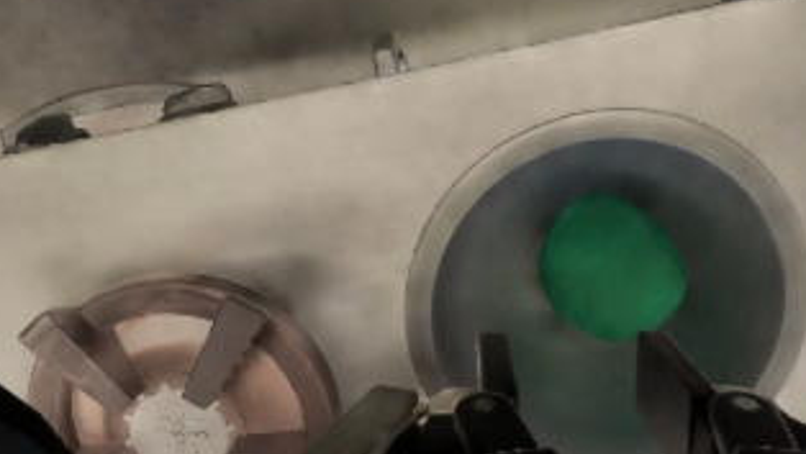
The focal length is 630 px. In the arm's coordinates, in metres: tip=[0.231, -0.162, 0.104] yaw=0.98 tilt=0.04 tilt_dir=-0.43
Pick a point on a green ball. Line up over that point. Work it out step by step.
Green ball: at (589, 250)
Spot straight below the gripper: (513, 225)
Gap right in the picture ~ 0.027 m
Gap up in the picture ~ 0.001 m
Picture right, in the arm's axes = (cos(yaw), sin(yaw)) = (cos(0.98), sin(0.98)) = (0.557, 0.830)
Picture up, in the arm's axes = (-sin(yaw), cos(yaw)) = (-0.830, 0.557)
Move = gap right * picture right + gap up * picture up = 0.027 * (0.557, 0.830) + 0.001 * (-0.830, 0.557) = (0.014, 0.023) m
Goal = tip + move = (0.231, -0.162) + (0.014, 0.023) = (0.245, -0.139) m
Length of the move = sqrt(0.014**2 + 0.023**2) = 0.027 m
Already lined up (within 0.02 m)? 0.027 >= 0.02, so no
